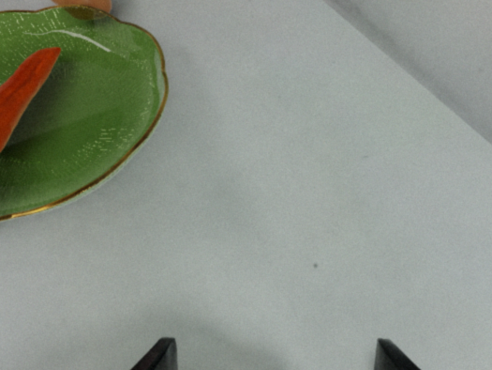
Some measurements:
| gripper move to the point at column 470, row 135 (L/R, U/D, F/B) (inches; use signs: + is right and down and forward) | (8.2, -3.3, 8.0) |
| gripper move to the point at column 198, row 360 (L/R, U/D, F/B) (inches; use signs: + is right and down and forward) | (-2.1, 2.5, 2.7) |
